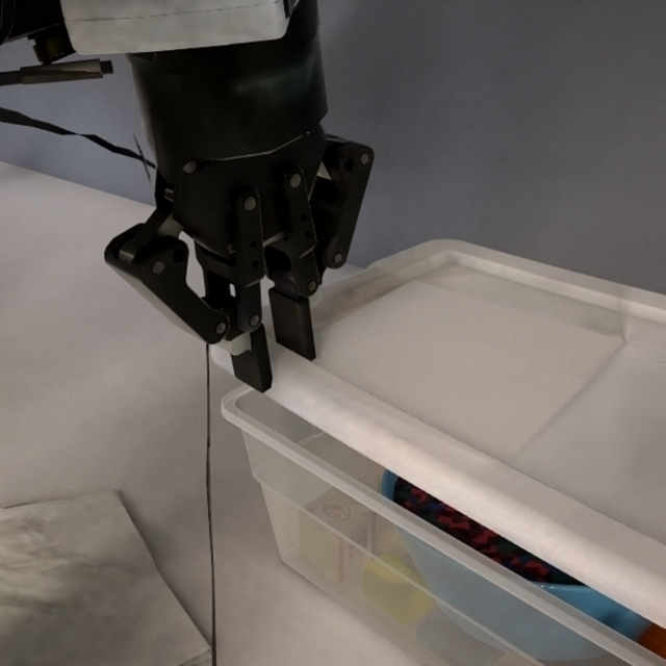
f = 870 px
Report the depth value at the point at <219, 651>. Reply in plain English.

The point at <219, 651> sits about 47.2 centimetres away.

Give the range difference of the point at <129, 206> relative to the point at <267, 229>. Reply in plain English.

by 72.4 centimetres

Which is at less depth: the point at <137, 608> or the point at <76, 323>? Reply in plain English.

The point at <137, 608> is nearer.

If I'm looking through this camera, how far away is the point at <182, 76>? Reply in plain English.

30.6 centimetres or so.

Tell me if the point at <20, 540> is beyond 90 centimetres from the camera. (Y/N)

N

